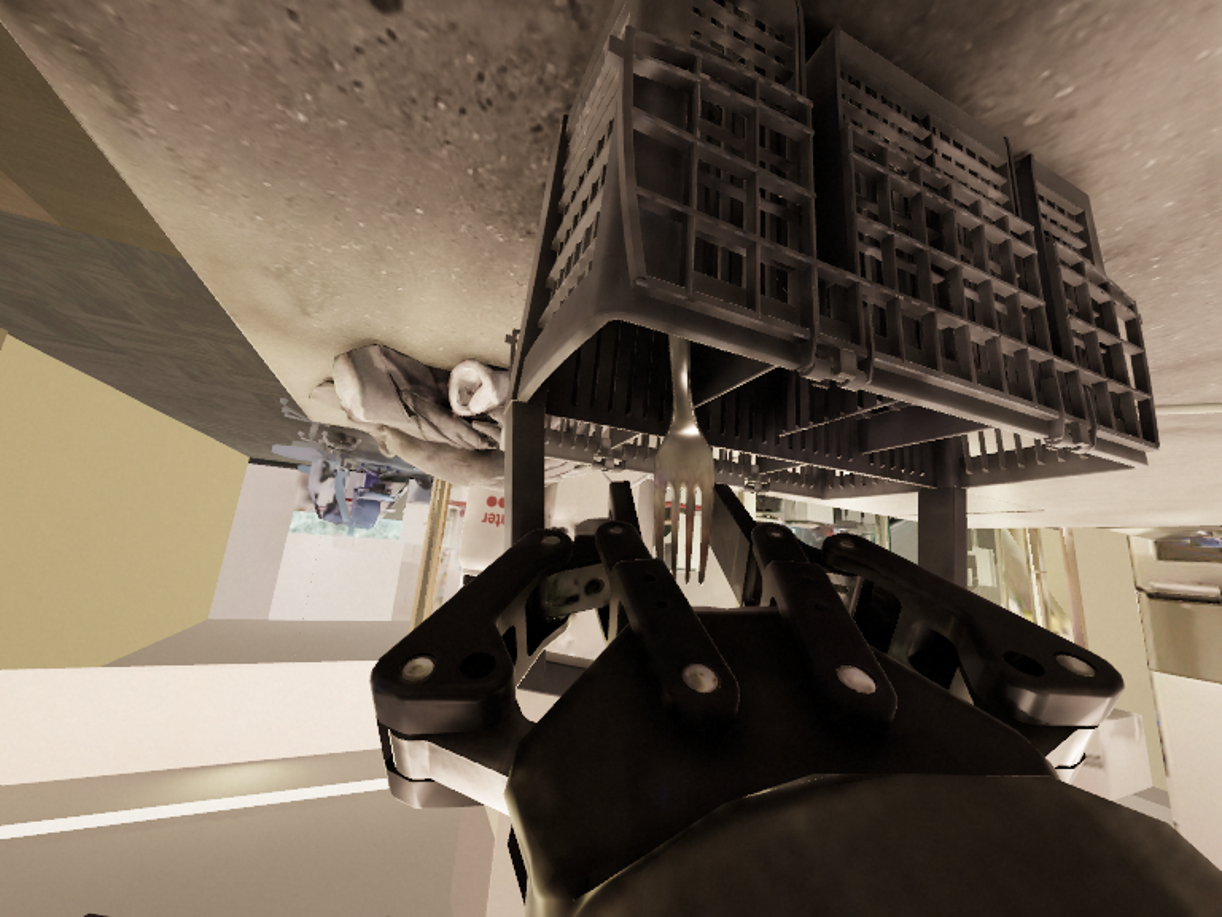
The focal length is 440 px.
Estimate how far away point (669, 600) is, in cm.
8.7
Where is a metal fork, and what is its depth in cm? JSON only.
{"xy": [681, 441], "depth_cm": 16.6}
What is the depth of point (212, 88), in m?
0.172
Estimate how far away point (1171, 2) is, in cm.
12.4
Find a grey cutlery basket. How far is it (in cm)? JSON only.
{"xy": [780, 282], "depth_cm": 11.6}
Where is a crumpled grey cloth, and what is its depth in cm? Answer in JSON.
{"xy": [425, 400], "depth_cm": 42.0}
